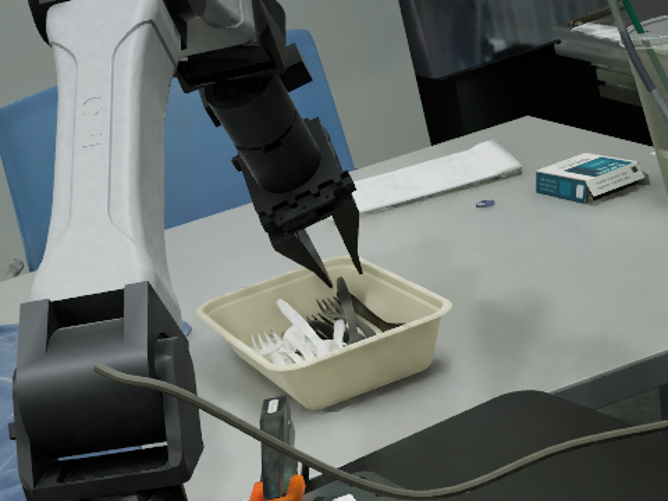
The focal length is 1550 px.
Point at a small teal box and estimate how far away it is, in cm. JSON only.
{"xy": [594, 180], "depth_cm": 148.0}
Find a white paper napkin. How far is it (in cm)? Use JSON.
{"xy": [408, 183], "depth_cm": 169.7}
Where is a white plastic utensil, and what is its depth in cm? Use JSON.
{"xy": [331, 344], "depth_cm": 119.7}
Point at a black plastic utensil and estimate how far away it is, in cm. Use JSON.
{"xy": [352, 327], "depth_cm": 123.7}
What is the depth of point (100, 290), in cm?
74.6
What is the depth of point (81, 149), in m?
0.796
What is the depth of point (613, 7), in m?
0.849
